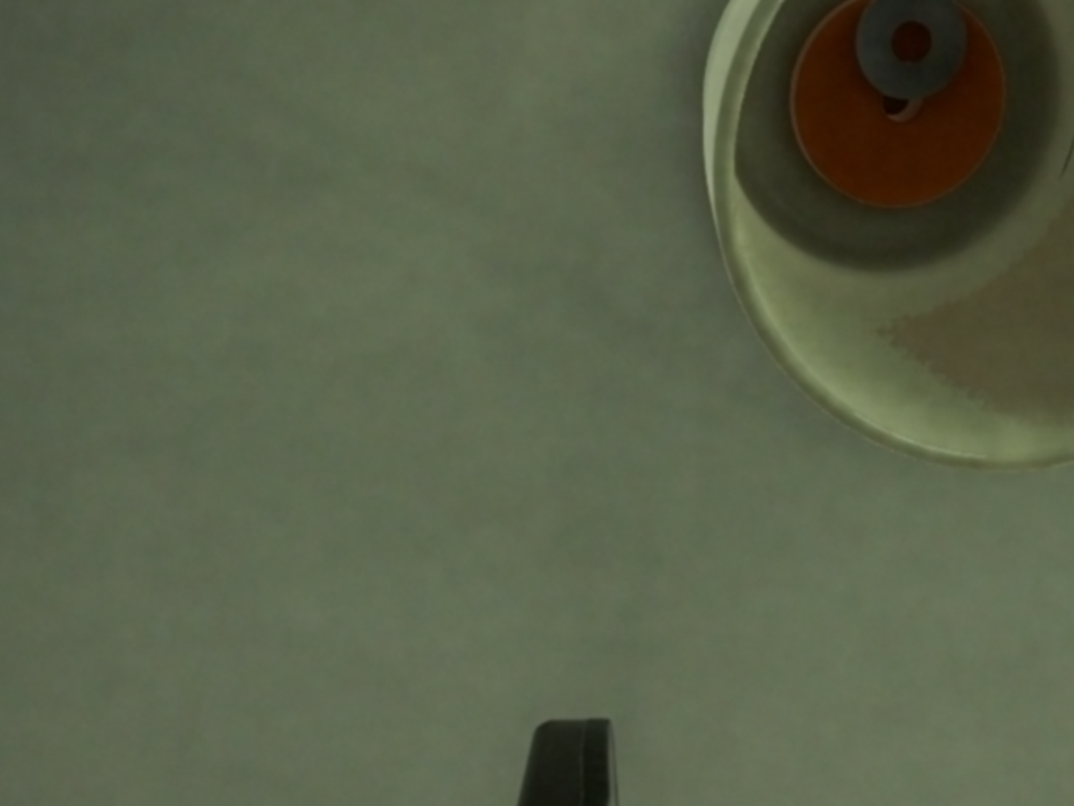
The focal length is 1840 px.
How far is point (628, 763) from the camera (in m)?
0.38
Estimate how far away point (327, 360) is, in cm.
34.5
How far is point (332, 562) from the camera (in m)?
0.36
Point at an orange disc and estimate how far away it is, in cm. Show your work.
Pixel: (833, 93)
Opposite edges: (792, 78), (1001, 120)
Size in pixels = √((1001 - 792)² + (120 - 78)²) = 213 px
Physical size ≈ 3.7 cm
Depth = focal length × physical size / size in pixels = 1840 × 3.7 / 213 = 32.0 cm
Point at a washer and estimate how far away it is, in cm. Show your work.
Pixel: (911, 83)
Opposite edges: (860, 16), (960, 66)
Size in pixels = √((960 - 860)² + (66 - 16)²) = 112 px
Physical size ≈ 1.9 cm
Depth = focal length × physical size / size in pixels = 1840 × 1.9 / 112 = 31.2 cm
